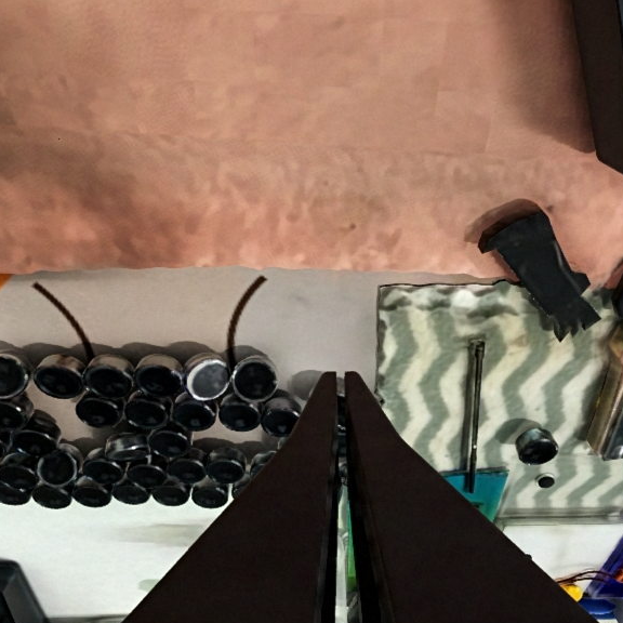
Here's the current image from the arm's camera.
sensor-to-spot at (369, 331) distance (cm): 17.6
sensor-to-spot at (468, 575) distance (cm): 4.9
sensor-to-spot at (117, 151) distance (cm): 13.8
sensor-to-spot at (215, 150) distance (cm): 13.7
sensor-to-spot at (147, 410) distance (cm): 18.6
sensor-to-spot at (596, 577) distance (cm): 26.7
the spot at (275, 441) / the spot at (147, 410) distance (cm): 5.6
